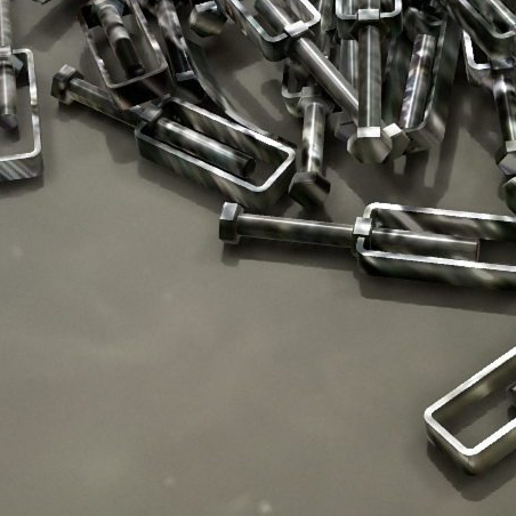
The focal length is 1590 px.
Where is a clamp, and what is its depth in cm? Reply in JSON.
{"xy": [188, 114], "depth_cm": 72.6}
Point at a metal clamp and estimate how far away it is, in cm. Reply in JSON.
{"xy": [18, 61], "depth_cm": 76.0}
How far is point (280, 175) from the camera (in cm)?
69.1
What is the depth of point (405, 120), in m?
0.693
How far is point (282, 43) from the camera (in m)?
0.717
